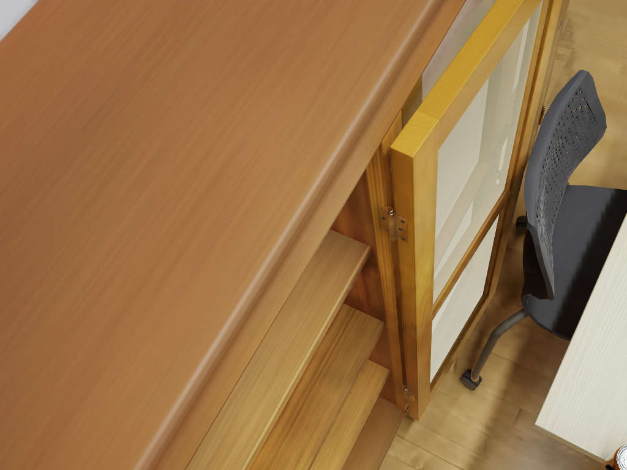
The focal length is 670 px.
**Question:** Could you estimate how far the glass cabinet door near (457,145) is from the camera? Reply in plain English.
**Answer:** About 88.6 cm from the camera.

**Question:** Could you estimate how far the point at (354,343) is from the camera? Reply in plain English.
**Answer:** About 125.7 cm from the camera.

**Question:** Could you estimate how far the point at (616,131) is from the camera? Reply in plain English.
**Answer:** About 227.9 cm from the camera.

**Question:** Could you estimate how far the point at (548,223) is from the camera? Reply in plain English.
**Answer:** About 137.9 cm from the camera.

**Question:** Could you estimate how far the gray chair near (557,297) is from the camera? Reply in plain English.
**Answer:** About 161.4 cm from the camera.

